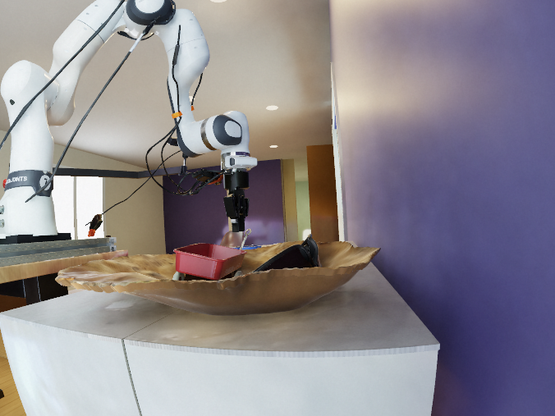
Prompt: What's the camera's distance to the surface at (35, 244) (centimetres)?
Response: 48.0 cm.

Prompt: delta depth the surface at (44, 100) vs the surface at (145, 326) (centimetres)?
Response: 28.9 cm.

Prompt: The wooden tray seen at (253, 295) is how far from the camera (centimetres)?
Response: 22.2 cm.

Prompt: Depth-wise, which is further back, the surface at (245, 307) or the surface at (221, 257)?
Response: The surface at (221, 257).

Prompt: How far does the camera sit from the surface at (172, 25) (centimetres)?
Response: 65.2 cm.

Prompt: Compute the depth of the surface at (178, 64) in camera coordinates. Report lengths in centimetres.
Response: 70.4 cm.

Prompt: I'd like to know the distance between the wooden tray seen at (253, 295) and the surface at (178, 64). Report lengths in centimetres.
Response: 69.1 cm.

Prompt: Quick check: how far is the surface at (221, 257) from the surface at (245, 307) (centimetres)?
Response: 11.7 cm.

